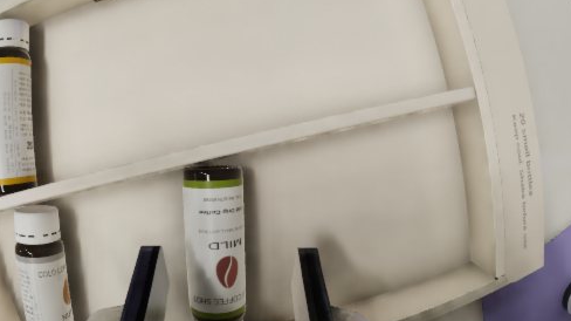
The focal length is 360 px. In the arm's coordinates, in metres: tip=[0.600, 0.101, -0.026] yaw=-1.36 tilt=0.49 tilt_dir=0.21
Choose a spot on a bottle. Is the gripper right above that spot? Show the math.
Bottle: pixel (8, 135)
Where the gripper would land: (230, 255)
Offset right in the picture ~ -0.094 m
Offset up in the picture ~ 0.047 m
Picture right, in the arm's axes = (cos(yaw), sin(yaw)) = (cos(-1.36), sin(-1.36)) = (0.209, -0.978)
Picture up, in the arm's axes = (-sin(yaw), cos(yaw)) = (0.978, 0.209)
Move = offset right * picture right + offset up * picture up = -0.094 * (0.209, -0.978) + 0.047 * (0.978, 0.209) = (0.026, 0.102) m
New position = tip + move = (0.600, 0.101) + (0.026, 0.102) = (0.626, 0.203) m
Distance to move = sqrt(0.026**2 + 0.102**2) = 0.105 m
Lined up (within 0.02 m)? 0.105 >= 0.02, so no
